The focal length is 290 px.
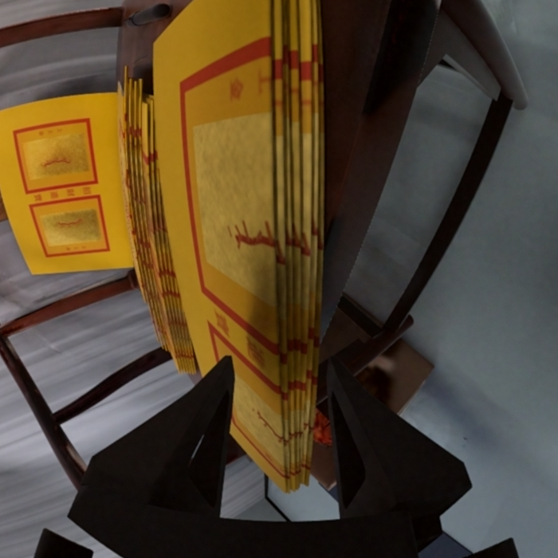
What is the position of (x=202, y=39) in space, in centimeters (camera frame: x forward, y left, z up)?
(8.6, 3.3, 9.9)

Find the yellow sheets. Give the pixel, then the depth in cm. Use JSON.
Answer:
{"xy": [135, 90], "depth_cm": 16.7}

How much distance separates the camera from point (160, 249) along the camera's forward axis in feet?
0.78

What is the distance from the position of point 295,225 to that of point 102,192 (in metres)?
0.45

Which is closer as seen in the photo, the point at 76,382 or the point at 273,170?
the point at 273,170

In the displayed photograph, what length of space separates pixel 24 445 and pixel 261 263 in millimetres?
1074

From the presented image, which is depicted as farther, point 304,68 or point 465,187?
point 465,187

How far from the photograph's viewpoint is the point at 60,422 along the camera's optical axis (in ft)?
1.13

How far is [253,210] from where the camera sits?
0.10 metres

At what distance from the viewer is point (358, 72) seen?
0.07m

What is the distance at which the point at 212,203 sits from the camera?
119 millimetres

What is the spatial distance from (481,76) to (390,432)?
276mm

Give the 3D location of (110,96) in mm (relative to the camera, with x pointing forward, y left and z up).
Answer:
(300, 242, 259)

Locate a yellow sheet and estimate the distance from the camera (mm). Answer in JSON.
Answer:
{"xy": [233, 36], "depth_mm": 72}

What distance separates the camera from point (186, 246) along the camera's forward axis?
16.4 cm

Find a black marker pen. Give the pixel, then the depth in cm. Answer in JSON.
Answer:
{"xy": [162, 11], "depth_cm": 13.4}

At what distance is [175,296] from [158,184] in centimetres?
12.2

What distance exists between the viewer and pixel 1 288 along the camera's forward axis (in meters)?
0.41

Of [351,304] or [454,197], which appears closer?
[454,197]

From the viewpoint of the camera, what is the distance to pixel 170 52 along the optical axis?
11.0 cm
